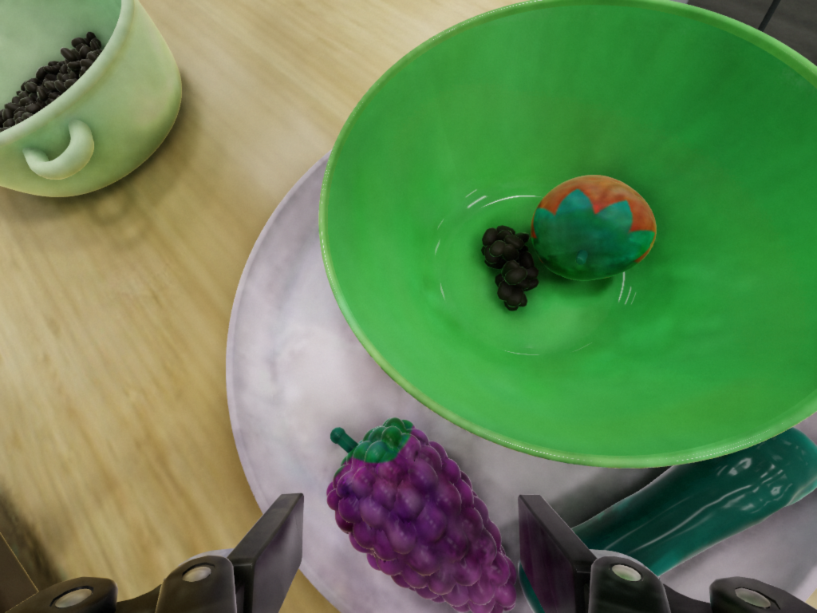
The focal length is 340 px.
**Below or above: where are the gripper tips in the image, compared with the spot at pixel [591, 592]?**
above

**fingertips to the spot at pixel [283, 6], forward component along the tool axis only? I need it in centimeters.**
about 10.8 cm

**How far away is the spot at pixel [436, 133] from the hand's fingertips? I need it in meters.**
about 0.151 m

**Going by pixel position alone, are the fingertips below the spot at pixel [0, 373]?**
yes

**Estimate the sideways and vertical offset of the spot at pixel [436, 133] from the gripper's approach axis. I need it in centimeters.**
1.2 cm right, then 15.0 cm up

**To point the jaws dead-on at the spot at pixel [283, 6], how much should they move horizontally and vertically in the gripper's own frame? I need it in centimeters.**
9.5 cm left, then 31.1 cm up

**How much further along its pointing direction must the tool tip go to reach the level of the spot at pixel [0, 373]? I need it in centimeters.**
about 7.5 cm

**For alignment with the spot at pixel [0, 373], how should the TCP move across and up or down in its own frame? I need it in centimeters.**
23.3 cm left, then 4.1 cm up

